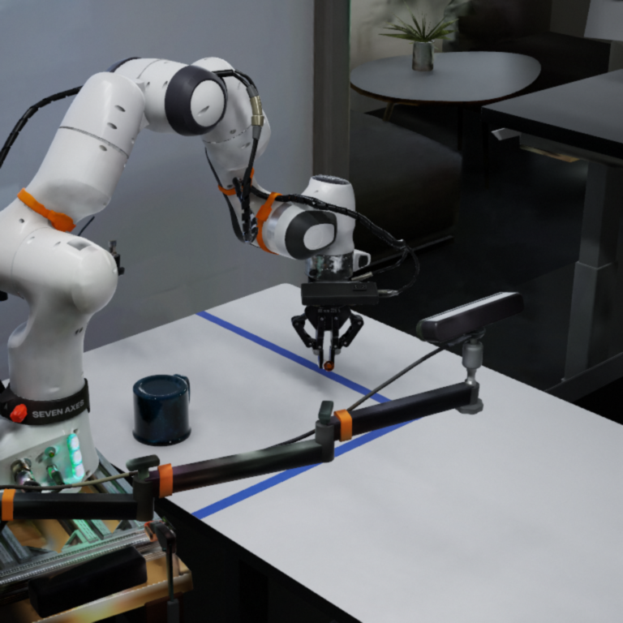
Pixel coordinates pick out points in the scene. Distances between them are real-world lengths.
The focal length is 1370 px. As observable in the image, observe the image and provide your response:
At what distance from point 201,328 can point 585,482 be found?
91.2 centimetres

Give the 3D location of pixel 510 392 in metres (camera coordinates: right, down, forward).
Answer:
(0.376, 0.153, 2.582)

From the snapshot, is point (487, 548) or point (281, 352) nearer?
point (487, 548)

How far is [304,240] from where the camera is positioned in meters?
2.322

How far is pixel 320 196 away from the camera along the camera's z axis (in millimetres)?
2356

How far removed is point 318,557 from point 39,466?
17.34 inches

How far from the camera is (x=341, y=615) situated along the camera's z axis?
1954mm

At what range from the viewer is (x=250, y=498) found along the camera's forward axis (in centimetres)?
222.2

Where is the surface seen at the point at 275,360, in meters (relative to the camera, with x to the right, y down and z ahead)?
(-0.071, 0.097, 2.694)

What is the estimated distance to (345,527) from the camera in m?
2.146

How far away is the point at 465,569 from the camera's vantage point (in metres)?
2.045

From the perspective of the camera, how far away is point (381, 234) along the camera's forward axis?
2.292 meters

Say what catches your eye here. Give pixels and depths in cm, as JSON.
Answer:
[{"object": "dark mug", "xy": [155, 402], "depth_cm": 234.2}]

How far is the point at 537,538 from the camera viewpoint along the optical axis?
2126 millimetres

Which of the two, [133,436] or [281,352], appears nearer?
[133,436]

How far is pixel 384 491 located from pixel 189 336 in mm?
705

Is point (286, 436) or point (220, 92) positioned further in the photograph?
point (286, 436)

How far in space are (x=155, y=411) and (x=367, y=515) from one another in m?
0.425
